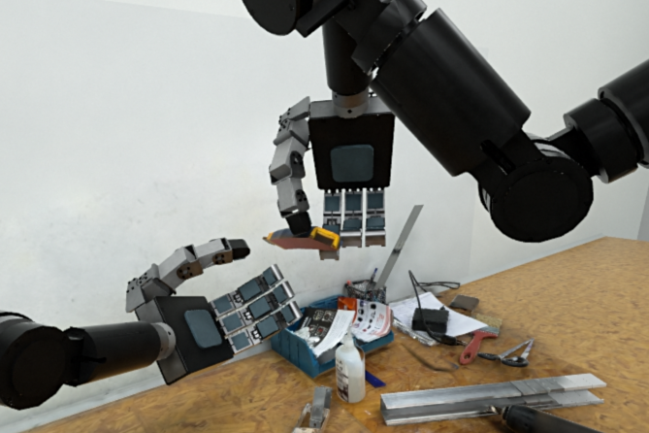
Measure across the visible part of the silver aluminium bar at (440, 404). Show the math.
Actual span ≈ 21.7 cm
Opposite edges: (380, 410), (507, 398)
Span in pixels = sqrt((507 - 380)^2 + (410 - 398)^2) = 128 px
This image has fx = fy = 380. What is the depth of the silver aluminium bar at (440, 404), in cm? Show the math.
Depth = focal length * actual span / span in pixels = 380 * 21.7 / 128 = 64.4 cm
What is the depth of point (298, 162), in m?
0.458
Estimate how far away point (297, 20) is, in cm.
28.1
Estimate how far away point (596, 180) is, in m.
1.487
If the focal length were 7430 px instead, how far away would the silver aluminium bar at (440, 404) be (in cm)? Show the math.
Depth = focal length * actual span / span in pixels = 7430 * 21.7 / 128 = 1259.6 cm
